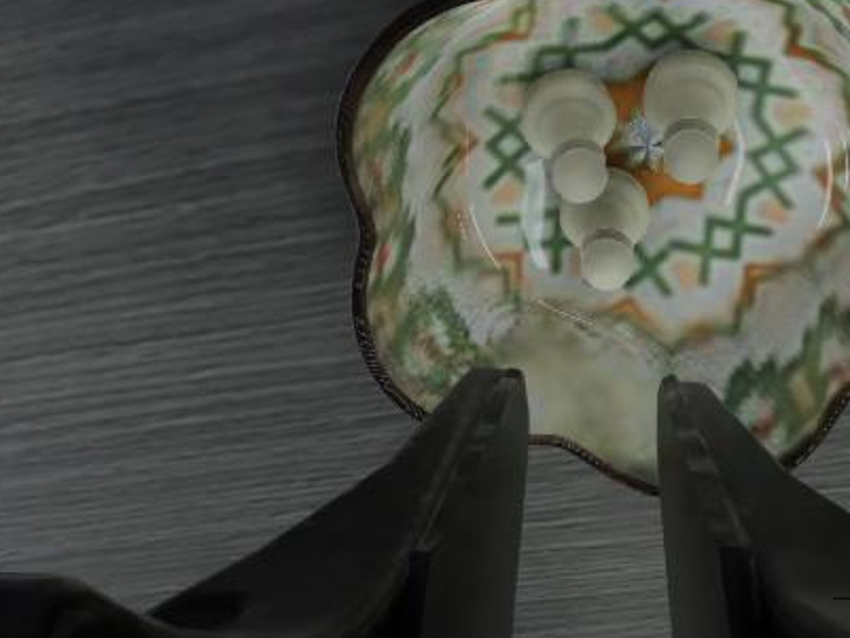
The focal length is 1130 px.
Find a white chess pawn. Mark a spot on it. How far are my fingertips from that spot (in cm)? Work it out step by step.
Where the fingertips would meet: at (591, 365), depth: about 14.1 cm
White chess pawn: at (573, 111), depth: about 18.1 cm
Forward = object depth - fingertip depth = 18.1 - 14.1 = 4.0 cm
Right of the fingertips: about -0.2 cm
Down from the fingertips: about -3.5 cm
Distance = sqrt(forward^2 + right^2 + down^2) = sqrt(4.0^2 + (-0.2)^2 + (-3.5)^2) = 5.3 cm
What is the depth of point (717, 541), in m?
0.09
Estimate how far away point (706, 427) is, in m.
0.12
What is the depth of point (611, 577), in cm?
26.4
